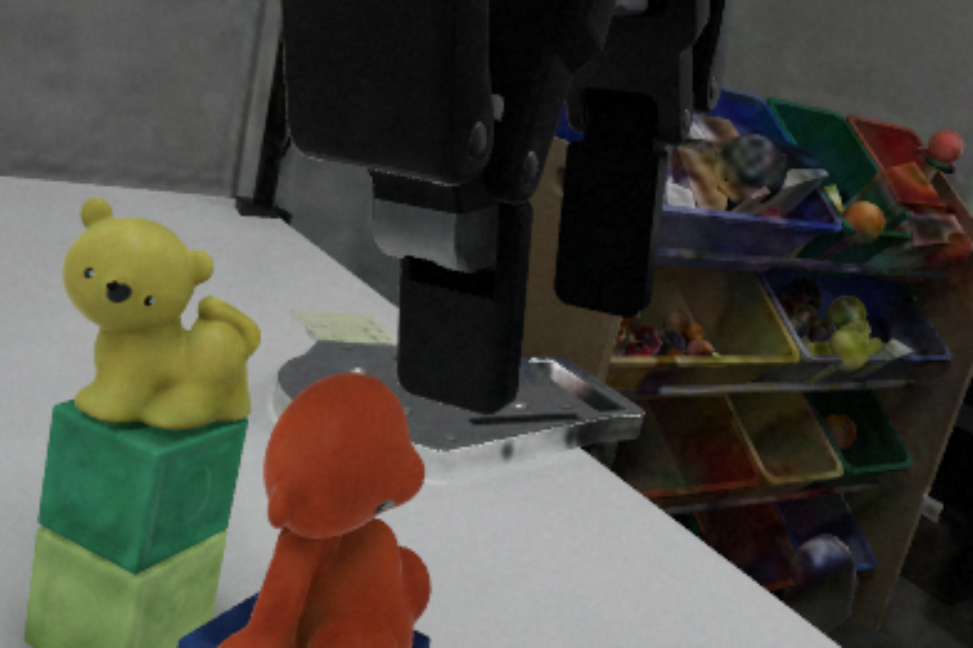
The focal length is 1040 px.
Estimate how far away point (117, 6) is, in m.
1.120
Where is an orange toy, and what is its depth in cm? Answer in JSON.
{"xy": [328, 597], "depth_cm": 28.8}
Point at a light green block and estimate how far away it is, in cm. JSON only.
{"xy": [115, 614], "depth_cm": 41.2}
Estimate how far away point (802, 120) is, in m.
1.716
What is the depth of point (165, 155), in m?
1.203
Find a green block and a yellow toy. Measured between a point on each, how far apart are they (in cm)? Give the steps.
Green block: at (135, 527), depth ~ 40.0 cm
Yellow toy: at (135, 294), depth ~ 39.0 cm
Gap in the image plane ~ 8.9 cm
Depth gap = 40.0 - 39.0 = 1.0 cm
Distance = sqrt(gap in the image plane**2 + depth gap**2) = sqrt(8.9**2 + 1.0**2) = 9.0 cm
